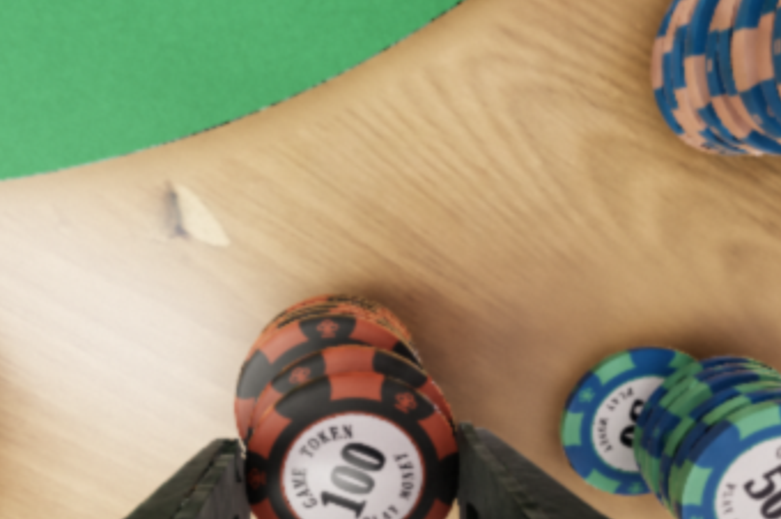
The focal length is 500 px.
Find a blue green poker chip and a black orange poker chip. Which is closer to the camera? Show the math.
Blue green poker chip: pixel (607, 465), depth ≈ 12.6 cm
Black orange poker chip: pixel (343, 476), depth ≈ 9.2 cm
Depths: 9.2 < 12.6
Closer to the camera: black orange poker chip
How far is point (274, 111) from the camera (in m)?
0.106
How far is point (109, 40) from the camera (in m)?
0.099
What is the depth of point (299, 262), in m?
0.115
